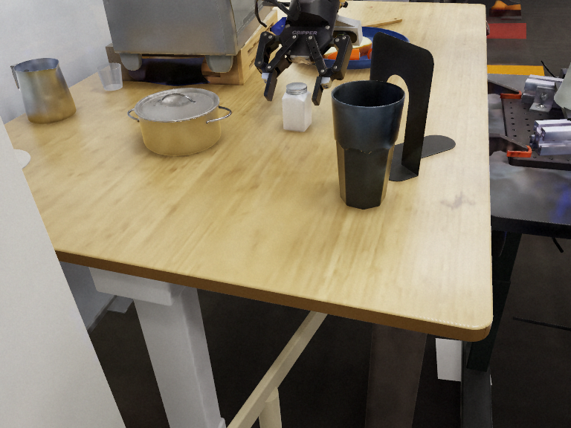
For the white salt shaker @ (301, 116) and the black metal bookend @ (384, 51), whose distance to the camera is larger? The white salt shaker.
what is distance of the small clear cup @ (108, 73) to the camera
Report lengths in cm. 92.4 cm.
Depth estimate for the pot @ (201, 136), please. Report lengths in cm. 71.3 cm.
